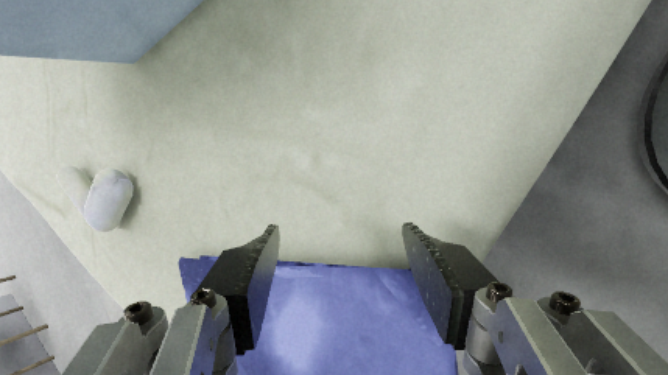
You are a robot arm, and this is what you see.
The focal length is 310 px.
State the up/down offset of the point at x=36, y=44 from the gripper's pointing line in the gripper's frame. In centimetres, please.
up 9.7 centimeters
Check: the point at x=351, y=226 lies to the left of the end effector? (Y/N)
N
How far to the left or right of where the gripper is pointing is the point at x=36, y=44 (centimetres)?
left 23.1 centimeters
20 centimeters forward along the gripper axis — would that still leave it short of the point at x=36, y=44? (Y/N)
N
In the approach direction, what's the distance between the fingertips and the point at x=351, y=226 (centimetres)?
6.8 centimeters
